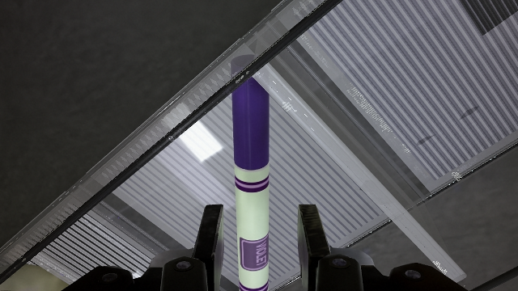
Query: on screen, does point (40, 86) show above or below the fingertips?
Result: Above
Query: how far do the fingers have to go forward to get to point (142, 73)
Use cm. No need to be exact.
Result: Approx. 3 cm
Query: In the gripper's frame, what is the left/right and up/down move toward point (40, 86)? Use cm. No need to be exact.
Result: 9 cm to the left; 5 cm up
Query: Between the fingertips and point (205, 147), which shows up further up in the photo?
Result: Point (205, 147)
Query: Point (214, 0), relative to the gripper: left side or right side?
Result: Left
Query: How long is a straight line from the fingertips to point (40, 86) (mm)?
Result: Approx. 106 mm
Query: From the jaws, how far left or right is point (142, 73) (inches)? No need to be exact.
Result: 2 in to the left
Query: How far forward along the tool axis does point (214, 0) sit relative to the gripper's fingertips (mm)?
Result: Approx. 25 mm
